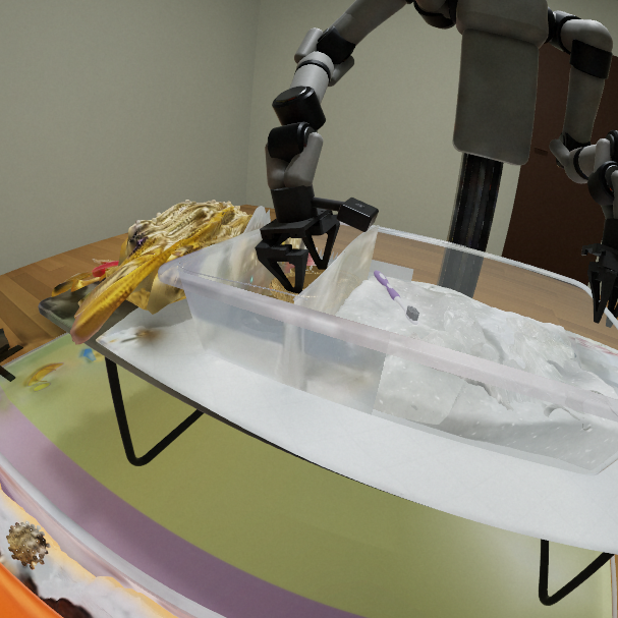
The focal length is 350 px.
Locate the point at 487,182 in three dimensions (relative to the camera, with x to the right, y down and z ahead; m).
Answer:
(0.434, -0.306, 0.727)

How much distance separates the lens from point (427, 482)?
245 millimetres

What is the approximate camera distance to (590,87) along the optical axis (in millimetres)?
420

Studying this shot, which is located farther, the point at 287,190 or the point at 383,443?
the point at 287,190

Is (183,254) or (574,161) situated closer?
(183,254)

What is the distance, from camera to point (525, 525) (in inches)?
7.85

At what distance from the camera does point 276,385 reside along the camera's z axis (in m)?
0.34

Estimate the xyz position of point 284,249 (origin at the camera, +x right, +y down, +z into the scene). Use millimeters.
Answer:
(-30, -72, 418)

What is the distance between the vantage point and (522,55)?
1.564ft

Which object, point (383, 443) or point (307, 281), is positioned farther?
point (307, 281)

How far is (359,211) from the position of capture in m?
0.40

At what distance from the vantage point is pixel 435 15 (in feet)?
1.74

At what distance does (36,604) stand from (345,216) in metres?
0.49

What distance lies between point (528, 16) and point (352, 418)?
0.80 meters

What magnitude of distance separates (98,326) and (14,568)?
0.30 meters

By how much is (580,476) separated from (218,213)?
54.2cm

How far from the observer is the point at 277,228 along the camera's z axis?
0.43 metres
